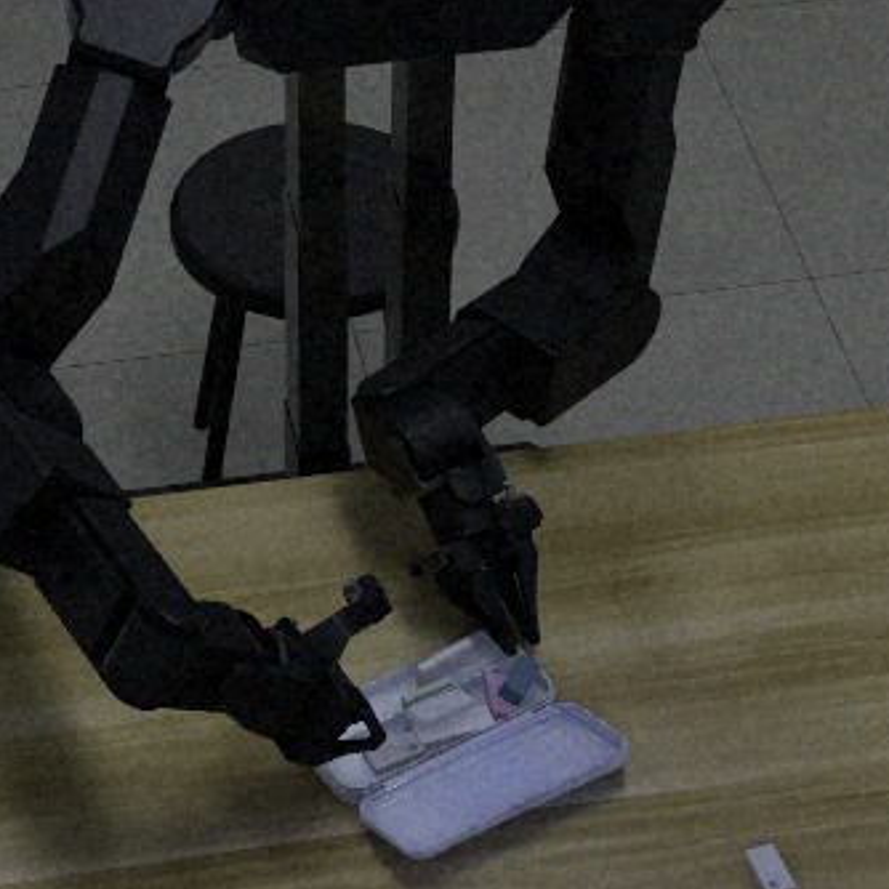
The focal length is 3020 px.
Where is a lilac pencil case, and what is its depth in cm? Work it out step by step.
Location: (456, 799)
Opposite edges: (361, 817), (595, 716)
Span in pixels = sqrt((595 - 361)**2 + (817 - 716)**2) = 255 px
Real span ~ 20.4 cm
Depth = focal length * real span / span in pixels = 3020 * 20.4 / 255 = 241.6 cm
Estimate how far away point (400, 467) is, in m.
2.40
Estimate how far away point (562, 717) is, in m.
2.37
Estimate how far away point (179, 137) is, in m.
4.16
